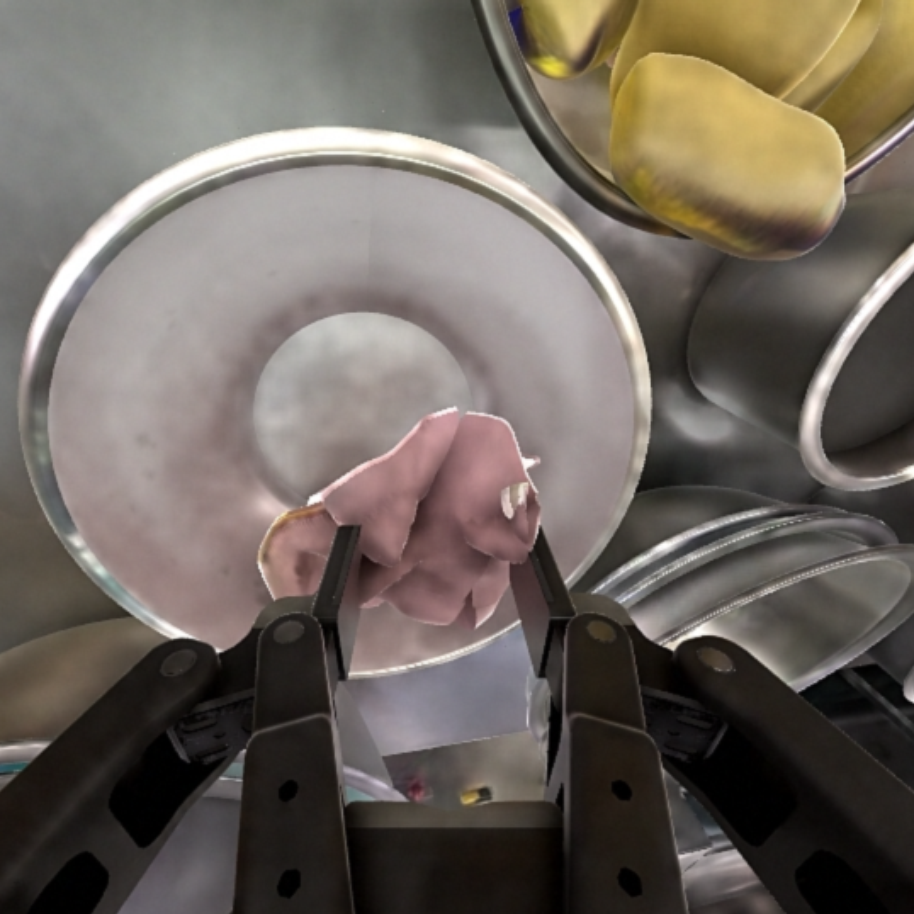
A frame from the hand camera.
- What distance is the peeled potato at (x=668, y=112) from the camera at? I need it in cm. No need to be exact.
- approx. 10 cm
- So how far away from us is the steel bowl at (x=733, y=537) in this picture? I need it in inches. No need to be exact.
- approx. 7 in
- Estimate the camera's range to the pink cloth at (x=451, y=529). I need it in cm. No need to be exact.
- approx. 13 cm
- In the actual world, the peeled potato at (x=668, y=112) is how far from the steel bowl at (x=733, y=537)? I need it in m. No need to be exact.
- approx. 0.16 m
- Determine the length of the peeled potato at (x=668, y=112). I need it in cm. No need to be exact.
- approx. 7 cm
